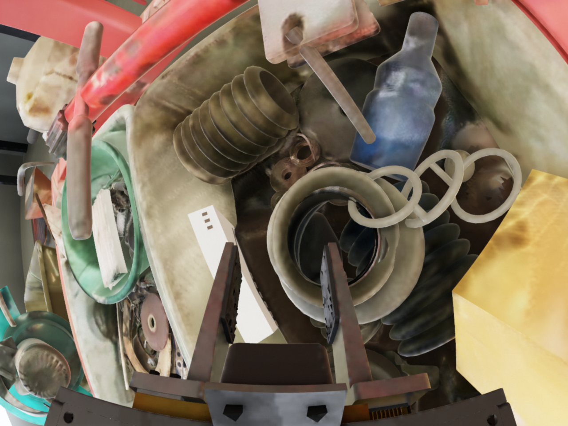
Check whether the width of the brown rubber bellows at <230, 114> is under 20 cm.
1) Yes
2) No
1
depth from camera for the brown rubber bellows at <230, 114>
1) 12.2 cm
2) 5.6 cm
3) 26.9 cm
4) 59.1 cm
3
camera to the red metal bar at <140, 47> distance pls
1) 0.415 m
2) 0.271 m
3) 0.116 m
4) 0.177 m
4
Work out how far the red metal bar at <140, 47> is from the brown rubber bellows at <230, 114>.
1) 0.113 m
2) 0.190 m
1
